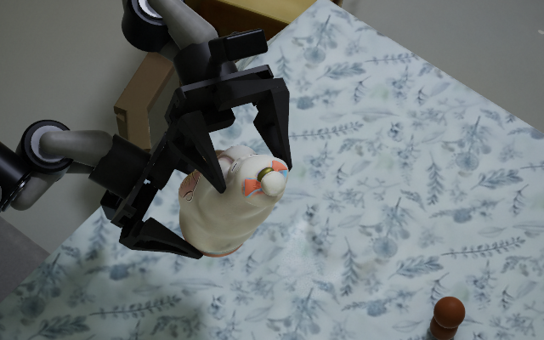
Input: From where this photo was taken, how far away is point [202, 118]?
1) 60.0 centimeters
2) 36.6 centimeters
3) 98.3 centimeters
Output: 3)
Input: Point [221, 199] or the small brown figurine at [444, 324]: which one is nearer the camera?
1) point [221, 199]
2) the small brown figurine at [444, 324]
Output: 1)
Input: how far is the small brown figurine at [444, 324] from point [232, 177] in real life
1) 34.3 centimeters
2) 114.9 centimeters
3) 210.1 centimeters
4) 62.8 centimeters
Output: 1)
